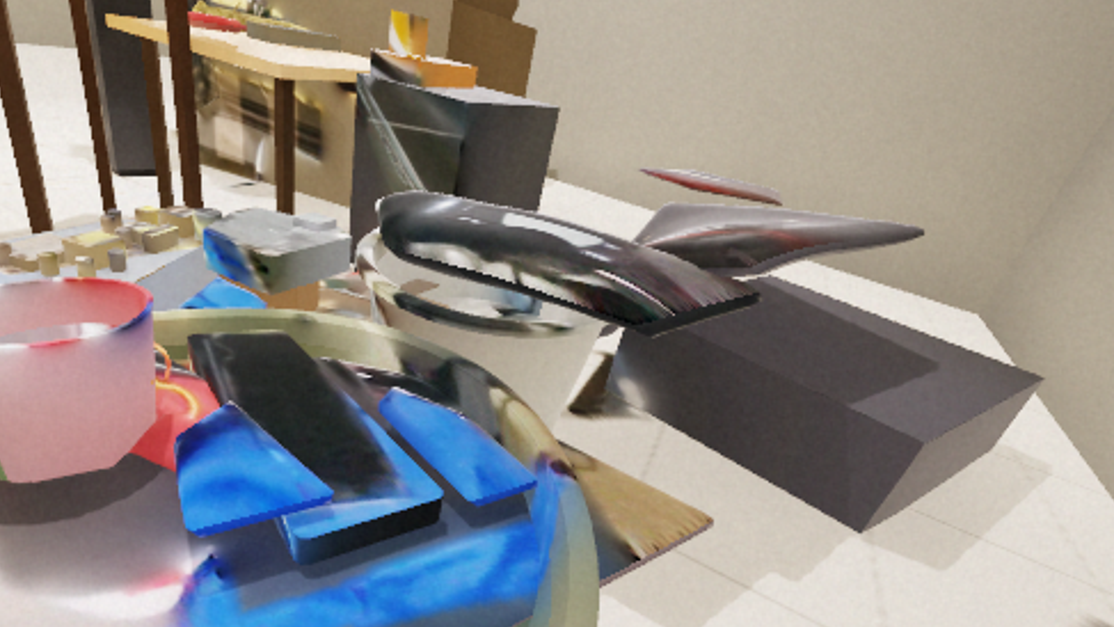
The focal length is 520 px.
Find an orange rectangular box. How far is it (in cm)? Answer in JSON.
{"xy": [403, 46], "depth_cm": 79.4}
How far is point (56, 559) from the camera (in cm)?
25.9
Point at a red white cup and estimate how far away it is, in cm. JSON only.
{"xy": [60, 355], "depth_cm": 27.4}
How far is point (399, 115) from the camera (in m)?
0.79
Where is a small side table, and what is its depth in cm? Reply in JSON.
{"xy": [220, 49], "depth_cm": 75.0}
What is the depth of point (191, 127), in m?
0.81
